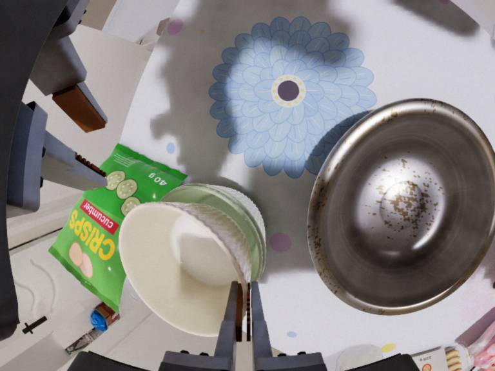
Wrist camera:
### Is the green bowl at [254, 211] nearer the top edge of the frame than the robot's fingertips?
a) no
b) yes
b

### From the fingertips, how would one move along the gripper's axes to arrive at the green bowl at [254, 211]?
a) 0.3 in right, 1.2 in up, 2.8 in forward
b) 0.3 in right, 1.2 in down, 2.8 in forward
a

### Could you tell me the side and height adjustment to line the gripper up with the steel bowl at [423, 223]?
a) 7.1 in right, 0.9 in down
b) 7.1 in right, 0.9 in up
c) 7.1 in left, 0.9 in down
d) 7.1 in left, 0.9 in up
b

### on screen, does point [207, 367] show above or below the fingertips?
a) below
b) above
a

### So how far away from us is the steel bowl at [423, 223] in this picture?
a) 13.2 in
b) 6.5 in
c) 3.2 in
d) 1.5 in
b

